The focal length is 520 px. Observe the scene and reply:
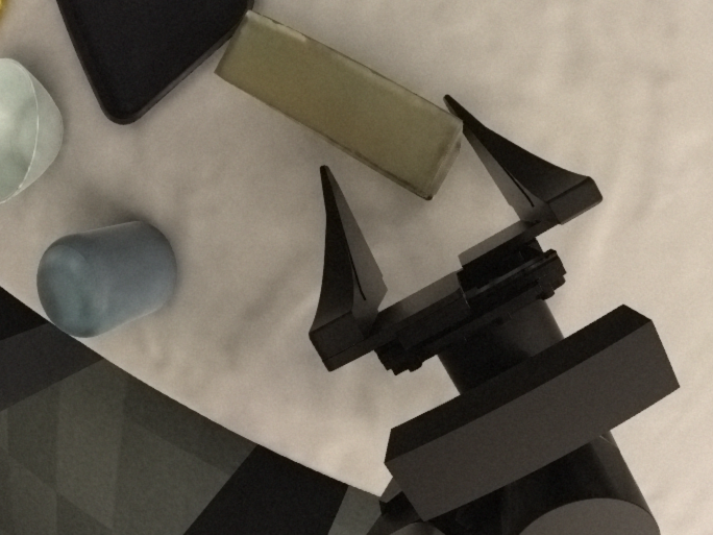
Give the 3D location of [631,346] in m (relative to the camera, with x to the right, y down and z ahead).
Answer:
(0.078, 0.024, 0.133)

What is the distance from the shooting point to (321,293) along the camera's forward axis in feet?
0.74

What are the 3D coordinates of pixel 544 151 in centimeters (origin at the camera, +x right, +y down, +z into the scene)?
(11.9, -7.4, 30.8)

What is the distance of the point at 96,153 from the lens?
0.38 meters

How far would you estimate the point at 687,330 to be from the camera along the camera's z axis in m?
0.30

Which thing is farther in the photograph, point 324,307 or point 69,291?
point 69,291

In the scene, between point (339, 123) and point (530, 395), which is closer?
point (530, 395)

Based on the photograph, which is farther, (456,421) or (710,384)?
(710,384)

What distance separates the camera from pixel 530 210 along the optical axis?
0.736 ft

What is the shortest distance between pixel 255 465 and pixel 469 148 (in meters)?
0.52

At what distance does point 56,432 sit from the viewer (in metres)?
1.43

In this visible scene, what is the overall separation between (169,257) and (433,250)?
0.19 m

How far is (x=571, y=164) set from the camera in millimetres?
306

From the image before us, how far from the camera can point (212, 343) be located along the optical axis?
386mm

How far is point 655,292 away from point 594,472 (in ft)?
0.64

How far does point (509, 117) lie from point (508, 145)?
9.7cm

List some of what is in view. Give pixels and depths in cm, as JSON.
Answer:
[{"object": "tall rectangular box", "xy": [285, 62], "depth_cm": 22.9}, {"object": "pale green bowl", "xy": [24, 122], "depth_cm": 39.1}, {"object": "blue grey cylinder", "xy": [117, 273], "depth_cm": 30.9}]

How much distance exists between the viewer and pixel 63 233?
0.41 metres
